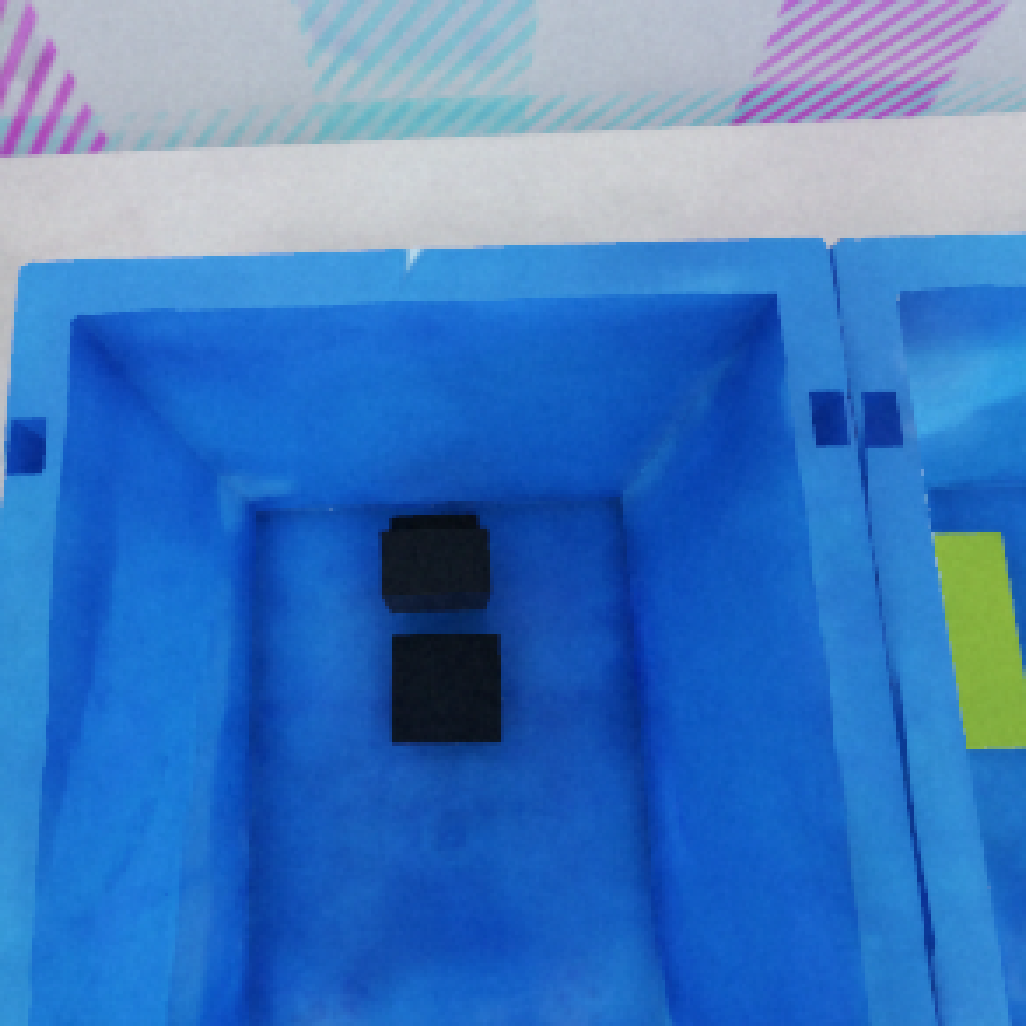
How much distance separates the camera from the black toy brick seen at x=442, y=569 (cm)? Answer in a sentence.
The black toy brick seen at x=442, y=569 is at a depth of 19.9 cm.
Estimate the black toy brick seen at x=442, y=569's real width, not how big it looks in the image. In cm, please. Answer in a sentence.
To fit around the black toy brick seen at x=442, y=569, the fingers should spread 3.1 cm.
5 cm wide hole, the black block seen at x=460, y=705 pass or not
Yes
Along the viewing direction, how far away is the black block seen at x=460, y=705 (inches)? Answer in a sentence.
The black block seen at x=460, y=705 sits 7.9 in from the camera.
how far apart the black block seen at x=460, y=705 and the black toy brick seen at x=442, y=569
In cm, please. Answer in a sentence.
From the black block seen at x=460, y=705 to the black toy brick seen at x=442, y=569 it is 4.0 cm.
